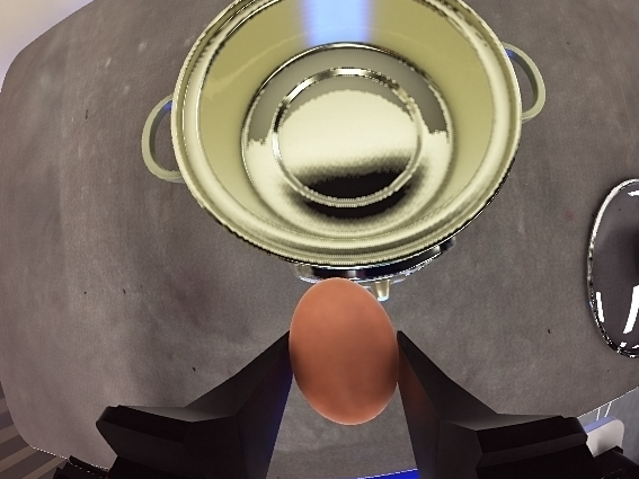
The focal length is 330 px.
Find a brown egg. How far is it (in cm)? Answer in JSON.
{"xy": [346, 355], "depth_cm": 10.5}
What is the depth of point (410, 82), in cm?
28.4
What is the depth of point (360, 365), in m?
0.11
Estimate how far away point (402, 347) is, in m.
0.12
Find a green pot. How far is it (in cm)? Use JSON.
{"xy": [283, 105], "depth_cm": 28.2}
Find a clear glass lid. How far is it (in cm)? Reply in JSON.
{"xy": [631, 291], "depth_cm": 29.7}
